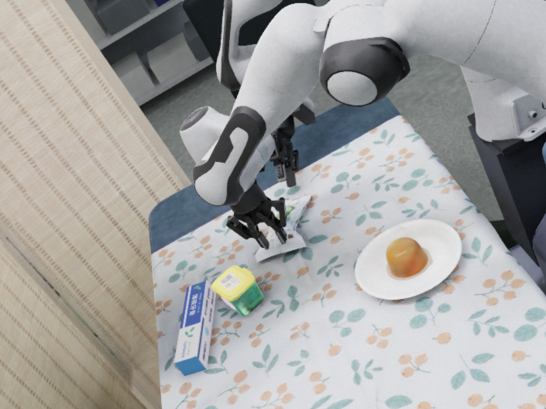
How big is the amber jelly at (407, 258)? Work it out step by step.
Actual size ≈ 8.3 cm
Edges: (386, 258), (431, 258)
Size in the image = 431 - 386 = 45 px
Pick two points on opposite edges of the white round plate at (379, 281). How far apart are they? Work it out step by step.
Actual size ≈ 20.3 cm
Edges: (358, 284), (458, 234)
Size in the image = sqrt((458 - 358)^2 + (284 - 234)^2) = 112 px
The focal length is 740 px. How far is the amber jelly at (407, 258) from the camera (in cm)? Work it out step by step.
Distance = focal length * actual size / size in the image = 740 * 8.3 / 45 = 136.5 cm
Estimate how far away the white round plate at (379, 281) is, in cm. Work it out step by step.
Distance = focal length * actual size / size in the image = 740 * 20.3 / 112 = 134.1 cm
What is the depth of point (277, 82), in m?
1.096
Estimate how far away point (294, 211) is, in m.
1.655
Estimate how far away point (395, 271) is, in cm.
135.8
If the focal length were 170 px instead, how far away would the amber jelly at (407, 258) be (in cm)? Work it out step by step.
Distance = focal length * actual size / size in the image = 170 * 8.3 / 45 = 31.4 cm
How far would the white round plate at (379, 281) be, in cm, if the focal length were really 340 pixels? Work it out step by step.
Distance = focal length * actual size / size in the image = 340 * 20.3 / 112 = 61.6 cm
